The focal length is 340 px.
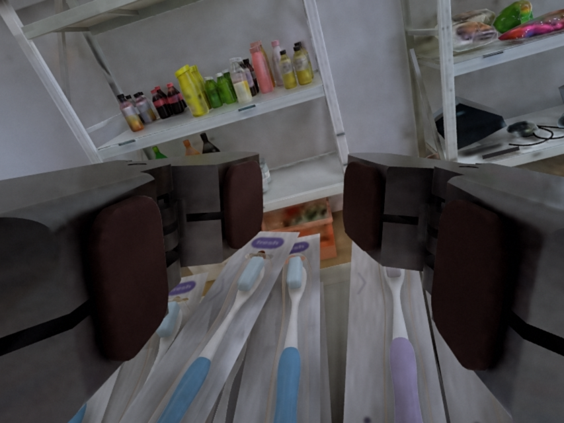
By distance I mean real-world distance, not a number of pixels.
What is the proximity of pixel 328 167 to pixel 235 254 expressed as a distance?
5.683 ft

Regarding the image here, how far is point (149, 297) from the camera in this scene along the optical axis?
73 mm

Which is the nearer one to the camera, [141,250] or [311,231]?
[141,250]

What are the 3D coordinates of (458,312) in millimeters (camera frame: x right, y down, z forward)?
(34, 19, 64)

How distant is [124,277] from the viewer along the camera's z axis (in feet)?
0.21

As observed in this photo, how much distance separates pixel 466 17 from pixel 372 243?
1.85m

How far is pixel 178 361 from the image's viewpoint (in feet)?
0.65

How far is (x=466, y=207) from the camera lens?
6.1 centimetres

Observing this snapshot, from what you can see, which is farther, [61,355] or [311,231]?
[311,231]

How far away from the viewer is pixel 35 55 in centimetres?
147.2

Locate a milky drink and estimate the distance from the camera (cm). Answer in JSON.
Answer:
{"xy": [242, 87], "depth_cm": 157.9}

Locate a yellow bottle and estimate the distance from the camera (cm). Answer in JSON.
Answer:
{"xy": [188, 86], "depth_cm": 158.5}

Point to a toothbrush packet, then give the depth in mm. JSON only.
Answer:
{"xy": [192, 369], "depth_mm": 178}

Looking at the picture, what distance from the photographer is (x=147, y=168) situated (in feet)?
0.29

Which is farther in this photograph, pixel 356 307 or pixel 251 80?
pixel 251 80

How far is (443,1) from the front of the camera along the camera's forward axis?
4.128 ft

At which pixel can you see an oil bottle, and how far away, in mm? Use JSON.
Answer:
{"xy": [301, 60], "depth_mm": 1537}

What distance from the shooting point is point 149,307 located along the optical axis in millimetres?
73

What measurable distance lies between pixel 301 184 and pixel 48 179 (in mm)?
1799

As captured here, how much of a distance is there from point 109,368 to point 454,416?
155mm

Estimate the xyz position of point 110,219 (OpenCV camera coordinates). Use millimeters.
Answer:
(-29, 1, 59)
